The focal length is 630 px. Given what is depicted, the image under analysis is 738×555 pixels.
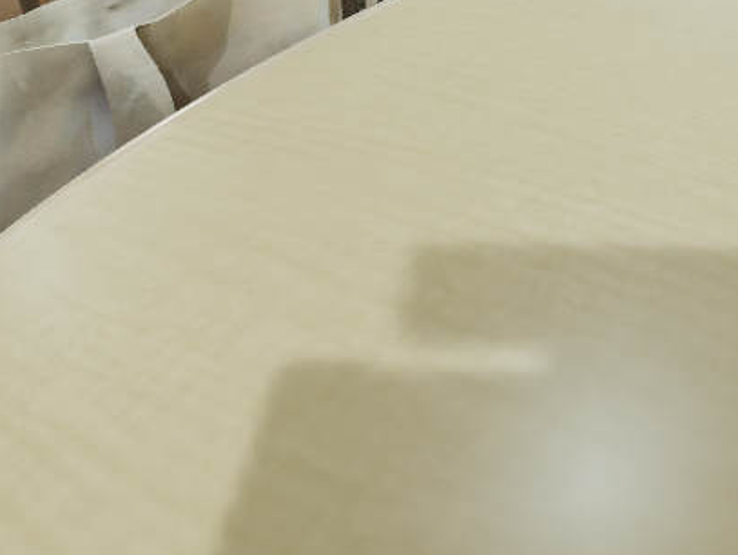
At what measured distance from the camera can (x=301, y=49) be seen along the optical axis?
302 millimetres

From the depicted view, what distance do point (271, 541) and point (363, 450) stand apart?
0.087ft

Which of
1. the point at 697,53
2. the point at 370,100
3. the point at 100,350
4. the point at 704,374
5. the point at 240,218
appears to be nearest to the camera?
the point at 704,374

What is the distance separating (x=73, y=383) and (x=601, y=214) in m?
0.15

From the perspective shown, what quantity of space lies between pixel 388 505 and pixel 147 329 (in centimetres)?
7.9

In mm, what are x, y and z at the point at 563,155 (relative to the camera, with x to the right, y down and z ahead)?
(66, -43, 208)

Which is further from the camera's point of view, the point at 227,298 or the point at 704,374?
the point at 227,298

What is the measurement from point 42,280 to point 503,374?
0.14 metres

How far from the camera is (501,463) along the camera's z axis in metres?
0.12

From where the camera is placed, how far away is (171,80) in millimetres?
308

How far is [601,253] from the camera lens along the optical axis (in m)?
0.17

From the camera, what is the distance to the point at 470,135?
22.1 cm

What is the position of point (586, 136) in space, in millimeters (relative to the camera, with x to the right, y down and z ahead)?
(78, -52, 218)

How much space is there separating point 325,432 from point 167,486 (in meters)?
0.04

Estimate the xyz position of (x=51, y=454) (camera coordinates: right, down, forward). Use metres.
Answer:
(-0.072, 0.038, 0.127)

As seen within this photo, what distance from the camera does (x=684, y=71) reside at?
26.9 centimetres

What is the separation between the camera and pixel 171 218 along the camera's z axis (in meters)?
0.19

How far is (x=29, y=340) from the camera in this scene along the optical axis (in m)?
0.16

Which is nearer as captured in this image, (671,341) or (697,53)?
(671,341)

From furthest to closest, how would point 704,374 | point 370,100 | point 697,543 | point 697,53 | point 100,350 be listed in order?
point 697,53 > point 370,100 > point 100,350 > point 704,374 > point 697,543

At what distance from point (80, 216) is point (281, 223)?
0.244 ft

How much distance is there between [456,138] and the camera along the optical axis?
0.719ft

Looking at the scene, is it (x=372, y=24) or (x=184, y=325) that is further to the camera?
(x=372, y=24)
